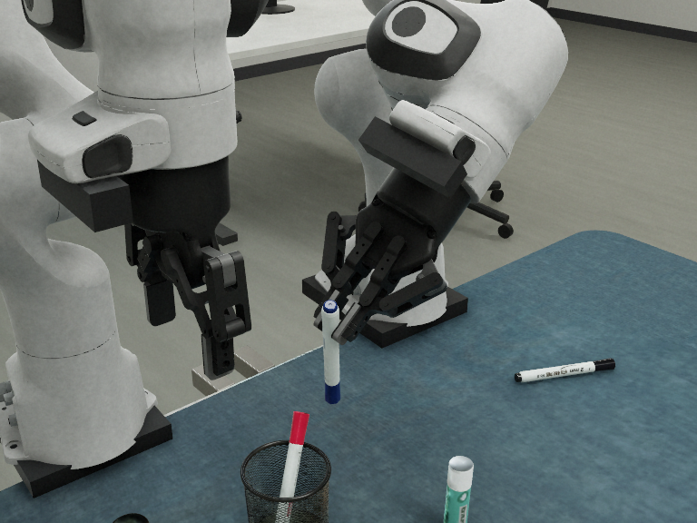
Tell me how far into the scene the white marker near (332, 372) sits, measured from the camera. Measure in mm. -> 773 millimetres.
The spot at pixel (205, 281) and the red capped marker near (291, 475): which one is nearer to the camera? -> The spot at pixel (205, 281).
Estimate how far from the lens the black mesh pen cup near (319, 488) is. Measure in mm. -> 796 millimetres.
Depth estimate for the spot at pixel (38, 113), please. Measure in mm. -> 827 millimetres.
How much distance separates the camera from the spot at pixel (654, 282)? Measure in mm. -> 1369 millimetres.
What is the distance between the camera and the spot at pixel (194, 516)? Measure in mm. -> 896 millimetres.
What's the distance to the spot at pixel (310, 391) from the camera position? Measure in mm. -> 1098 millimetres.
